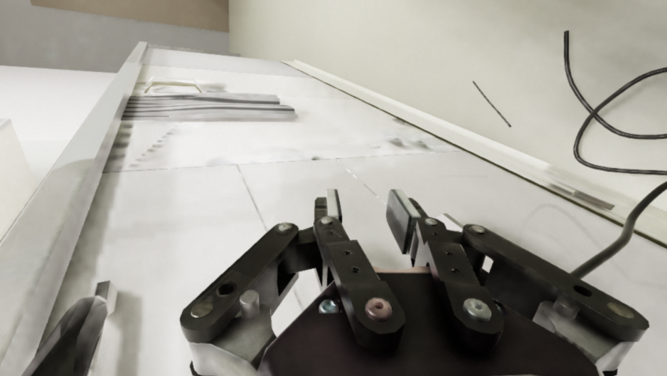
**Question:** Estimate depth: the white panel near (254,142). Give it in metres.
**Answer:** 0.575 metres

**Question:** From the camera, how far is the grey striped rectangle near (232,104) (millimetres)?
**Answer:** 736 millimetres

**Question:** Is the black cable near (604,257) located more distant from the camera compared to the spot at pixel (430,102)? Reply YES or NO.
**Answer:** NO

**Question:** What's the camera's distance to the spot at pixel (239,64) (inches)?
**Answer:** 59.2 inches

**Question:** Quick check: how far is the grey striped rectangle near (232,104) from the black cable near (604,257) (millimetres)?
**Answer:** 757 millimetres

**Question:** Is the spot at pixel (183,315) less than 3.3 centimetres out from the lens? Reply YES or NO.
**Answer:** NO

